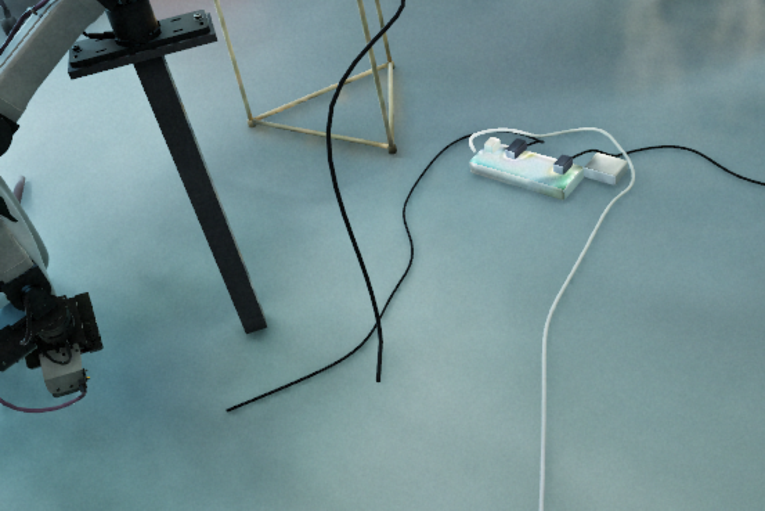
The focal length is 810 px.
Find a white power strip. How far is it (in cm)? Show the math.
Location: (491, 164)
Endpoints: (473, 157), (616, 183)
Size in pixels = sqrt((616 - 473)^2 + (183 - 157)^2) = 145 px
True size ≈ 32.3 cm
Distance from the camera = focal length * true size / size in pixels = 810 * 32.3 / 145 = 180.4 cm
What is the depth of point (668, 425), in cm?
127.7
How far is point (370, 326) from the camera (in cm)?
152.7
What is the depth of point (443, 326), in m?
1.50
